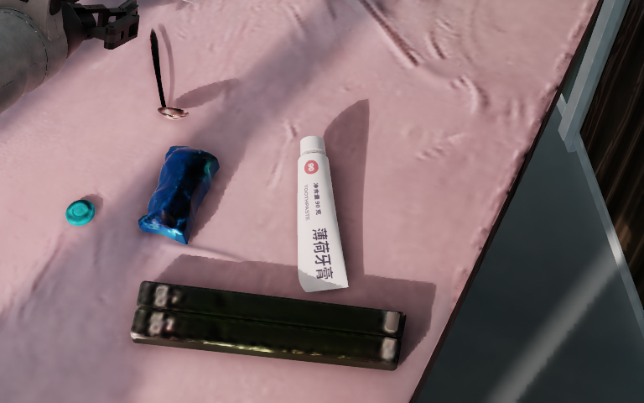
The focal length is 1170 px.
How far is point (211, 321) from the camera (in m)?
1.176
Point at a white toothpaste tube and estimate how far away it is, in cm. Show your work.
Location: (316, 184)
Edge pixels: (303, 155), (324, 290)
Size in the image = sqrt((324 - 303)^2 + (290 - 155)^2) = 137 px
True size: about 15.4 cm
Distance = focal length * true size / size in the image = 1170 * 15.4 / 137 = 131.5 cm
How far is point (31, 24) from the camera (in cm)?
116.5
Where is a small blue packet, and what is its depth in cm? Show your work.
Location: (182, 197)
Edge pixels: (162, 234), (197, 149)
Size in the image = sqrt((197 - 162)^2 + (234 - 149)^2) = 92 px
True size: about 10.3 cm
Distance = focal length * true size / size in the image = 1170 * 10.3 / 92 = 131.0 cm
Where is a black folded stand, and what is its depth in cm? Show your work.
Location: (179, 327)
Edge pixels: (135, 311), (401, 342)
Size in the image = sqrt((401 - 135)^2 + (342 - 311)^2) = 268 px
True size: about 26.9 cm
Distance = focal length * true size / size in the image = 1170 * 26.9 / 268 = 117.4 cm
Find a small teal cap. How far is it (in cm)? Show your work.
Location: (83, 213)
Edge pixels: (65, 212), (95, 212)
Size in the image = 95 - 65 = 30 px
True size: about 3.2 cm
Distance = focal length * true size / size in the image = 1170 * 3.2 / 30 = 124.8 cm
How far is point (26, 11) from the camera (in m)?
1.172
